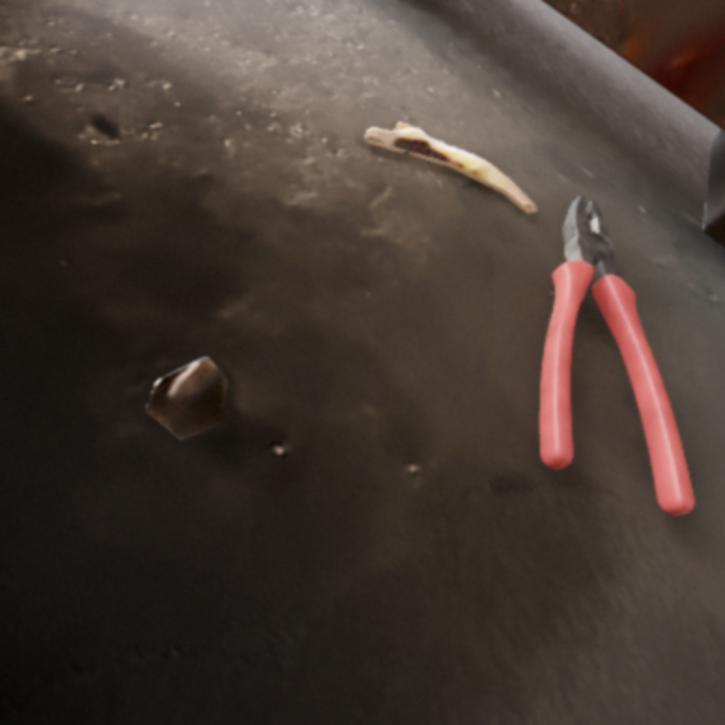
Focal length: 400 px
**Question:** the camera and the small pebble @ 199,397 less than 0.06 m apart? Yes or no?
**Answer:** no

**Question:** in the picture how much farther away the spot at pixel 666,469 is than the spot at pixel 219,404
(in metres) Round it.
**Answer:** 0.05 m

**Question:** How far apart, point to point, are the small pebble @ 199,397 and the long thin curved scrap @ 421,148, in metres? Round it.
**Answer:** 0.21 m

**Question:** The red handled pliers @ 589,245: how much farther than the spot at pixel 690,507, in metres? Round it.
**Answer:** 0.08 m

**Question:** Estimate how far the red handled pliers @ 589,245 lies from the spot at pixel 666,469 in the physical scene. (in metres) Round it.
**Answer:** 0.14 m

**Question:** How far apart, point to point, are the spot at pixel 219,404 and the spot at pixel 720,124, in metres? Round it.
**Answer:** 0.44 m

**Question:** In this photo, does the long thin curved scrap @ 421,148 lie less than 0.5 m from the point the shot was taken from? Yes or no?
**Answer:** yes

